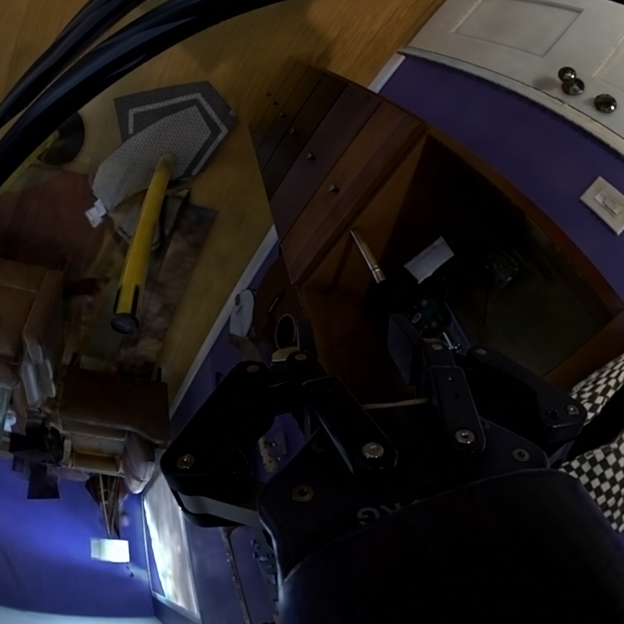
Prompt: Is the cabinet top drawer seen at x=329, y=202 more than 70 centimeters from where the picture was taken? True or false?
Response: False.

Prompt: distance from camera to the light switch seen at x=594, y=204? Reply in plain English.
Response: The image puts the light switch seen at x=594, y=204 at a depth of 48.1 centimeters.

Prompt: In the actual world, the big guitar seen at x=227, y=544 is how far from the light switch seen at x=594, y=204? Reply in plain English.
Response: A straight line from the big guitar seen at x=227, y=544 to the light switch seen at x=594, y=204 would be 169.1 centimeters long.

Prompt: i need the depth for the yellow cylinder seen at x=124, y=302
Reply in plain English.
Response: The scene depth at the yellow cylinder seen at x=124, y=302 is 66.8 centimeters.

Prompt: How distant is the cabinet top drawer seen at x=329, y=202 from the yellow cylinder seen at x=124, y=302? Reply in plain English.
Response: The vector from the yellow cylinder seen at x=124, y=302 to the cabinet top drawer seen at x=329, y=202 has a length of 50.6 centimeters.

Prompt: Say the depth of the big guitar seen at x=227, y=544. Reply in plain English.
Response: Looking through the camera, the big guitar seen at x=227, y=544 is about 112.6 centimeters away.

Prompt: Quick one: depth of the folded white paper seen at x=425, y=267? Reply in plain English.
Response: Along the camera's viewing axis, the folded white paper seen at x=425, y=267 is 61.8 centimeters out.

